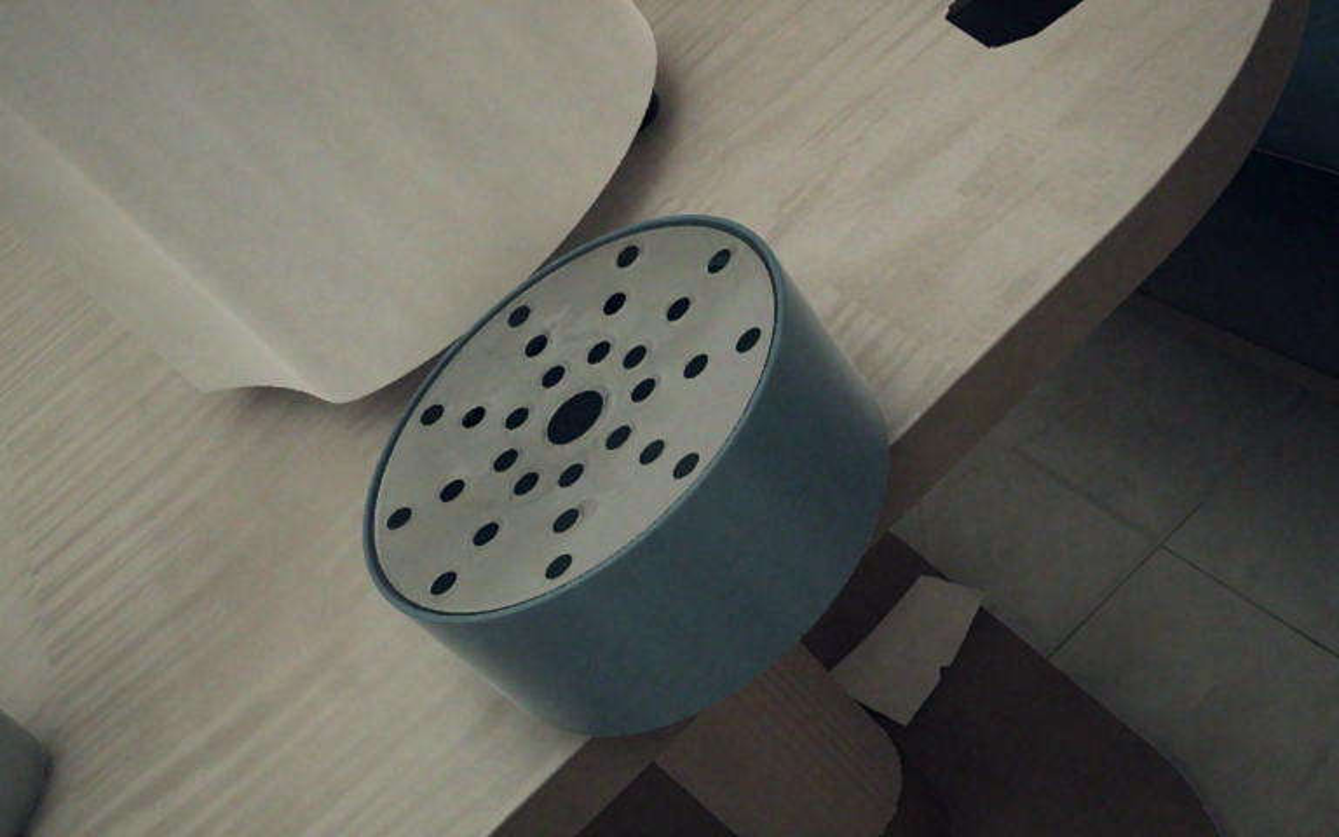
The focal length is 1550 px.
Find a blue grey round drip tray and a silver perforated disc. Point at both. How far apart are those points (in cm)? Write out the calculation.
Blue grey round drip tray: at (698, 612), depth ≈ 32.0 cm
Silver perforated disc: at (605, 529), depth ≈ 31.9 cm
Difference in the image plane ≈ 2.6 cm
Depth difference = 32.0 − 31.9 = 0.1 cm
Distance = √(difference in the image plane² + depth difference²) = √(2.6² + 0.1²) = 2.6 cm
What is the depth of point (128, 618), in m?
0.520
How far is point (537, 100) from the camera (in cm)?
46.5
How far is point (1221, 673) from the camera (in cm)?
112.5
